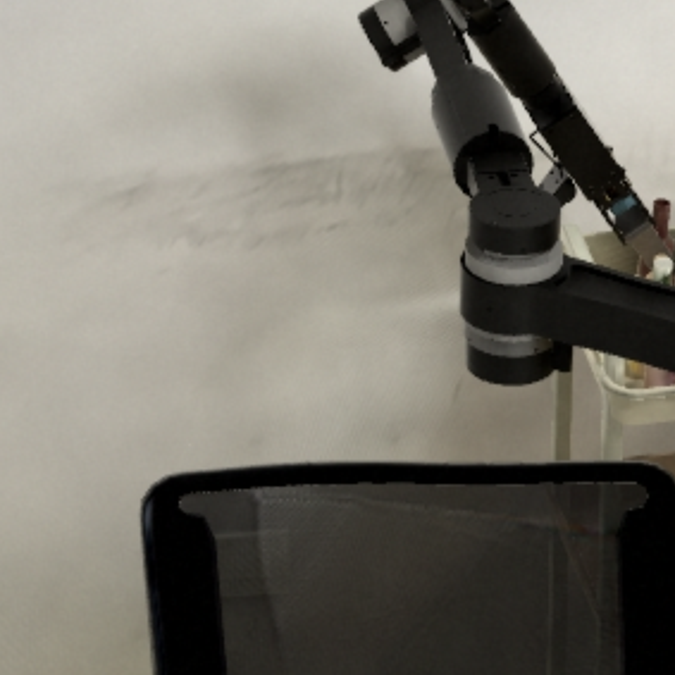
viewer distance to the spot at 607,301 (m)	4.12
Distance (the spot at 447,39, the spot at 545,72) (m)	0.16
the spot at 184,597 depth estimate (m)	4.45
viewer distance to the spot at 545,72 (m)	4.52
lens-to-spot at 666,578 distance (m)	4.44
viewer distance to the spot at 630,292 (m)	4.14
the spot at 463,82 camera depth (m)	4.29
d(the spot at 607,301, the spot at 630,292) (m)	0.03
